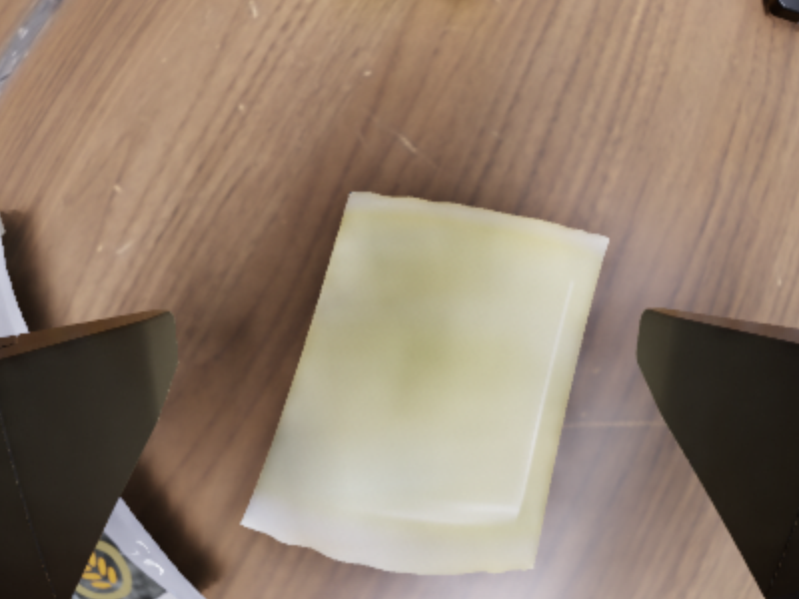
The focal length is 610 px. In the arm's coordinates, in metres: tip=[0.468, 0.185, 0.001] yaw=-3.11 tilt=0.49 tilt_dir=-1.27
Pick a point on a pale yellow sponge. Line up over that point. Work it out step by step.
Pale yellow sponge: at (458, 292)
Where the gripper would land: (428, 364)
Gap right in the picture ≈ 0.009 m
Gap up in the picture ≈ 0.019 m
Picture right, in the arm's axes = (cos(yaw), sin(yaw)) = (cos(-3.11), sin(-3.11)) = (-1.000, -0.032)
Picture up, in the arm's axes = (-sin(yaw), cos(yaw)) = (0.032, -1.000)
Move = gap right × picture right + gap up × picture up = 0.009 × (-1.000, -0.032) + 0.019 × (0.032, -1.000) = (-0.008, -0.019) m
Goal = tip + move = (0.468, 0.185) + (-0.008, -0.019) = (0.460, 0.166) m
Distance to move = √((-0.008)² + (-0.019)²) = 0.021 m
Lined up to begin with (within 0.02 m)? 0.021 ≥ 0.02, so no
